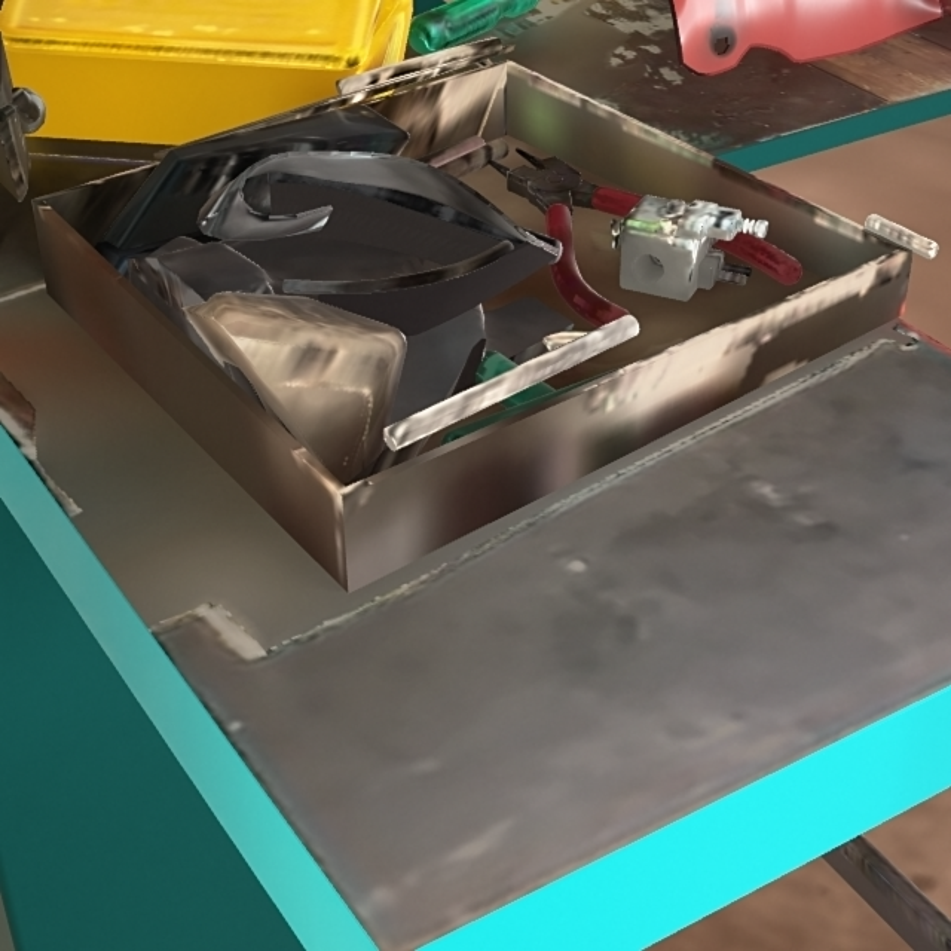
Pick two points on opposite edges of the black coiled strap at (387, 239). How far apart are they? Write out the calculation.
True size ~ 11.5 cm
Opposite edges: (230, 182), (512, 285)
Size in the image = sqrt((512 - 230)**2 + (285 - 182)**2) = 300 px
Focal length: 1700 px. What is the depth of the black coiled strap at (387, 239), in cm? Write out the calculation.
Depth = focal length * true size / size in the image = 1700 * 11.5 / 300 = 65.2 cm
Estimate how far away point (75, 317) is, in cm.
70.7
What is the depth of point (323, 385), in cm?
55.8
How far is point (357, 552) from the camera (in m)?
0.552
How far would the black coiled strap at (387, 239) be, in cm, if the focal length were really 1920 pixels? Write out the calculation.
Depth = focal length * true size / size in the image = 1920 * 11.5 / 300 = 73.6 cm
